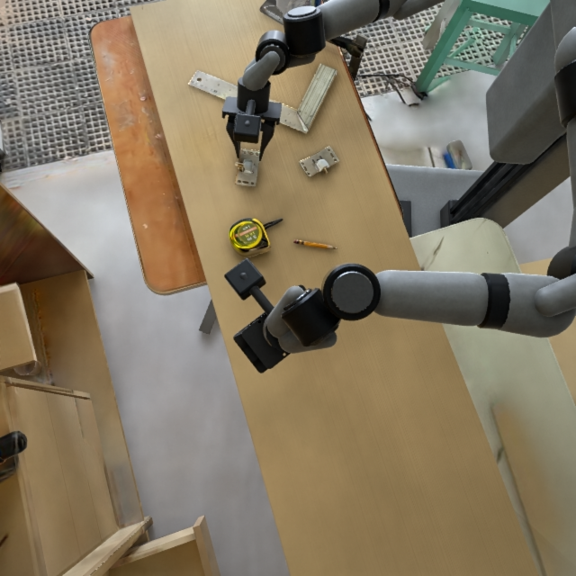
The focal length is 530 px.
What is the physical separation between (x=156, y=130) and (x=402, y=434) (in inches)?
29.10

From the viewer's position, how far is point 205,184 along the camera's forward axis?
1.001 m

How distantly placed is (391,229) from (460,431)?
1.270ft

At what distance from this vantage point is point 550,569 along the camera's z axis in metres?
0.889

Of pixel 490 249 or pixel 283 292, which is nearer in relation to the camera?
pixel 283 292

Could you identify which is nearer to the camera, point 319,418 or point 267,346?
point 267,346

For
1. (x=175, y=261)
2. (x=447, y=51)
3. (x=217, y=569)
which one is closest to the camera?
(x=175, y=261)

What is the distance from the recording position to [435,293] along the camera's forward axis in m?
0.578

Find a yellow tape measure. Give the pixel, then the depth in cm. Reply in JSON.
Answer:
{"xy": [255, 243], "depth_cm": 93.4}

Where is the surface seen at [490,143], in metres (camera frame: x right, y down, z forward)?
(0.397, -0.283, 1.030)

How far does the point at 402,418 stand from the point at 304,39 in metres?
0.648

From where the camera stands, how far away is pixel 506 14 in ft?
5.253

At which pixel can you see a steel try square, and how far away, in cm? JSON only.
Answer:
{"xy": [320, 82], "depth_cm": 106.3}

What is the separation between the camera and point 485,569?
0.862 meters

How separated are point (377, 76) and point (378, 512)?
1.638 m

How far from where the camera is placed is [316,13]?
821 millimetres

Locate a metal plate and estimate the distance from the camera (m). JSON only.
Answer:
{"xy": [244, 170], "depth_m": 0.990}

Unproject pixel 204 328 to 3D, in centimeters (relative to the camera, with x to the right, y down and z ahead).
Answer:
(-26.5, 13.1, 167.8)

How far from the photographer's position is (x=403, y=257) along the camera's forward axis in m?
0.992

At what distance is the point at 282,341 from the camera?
26.14 inches
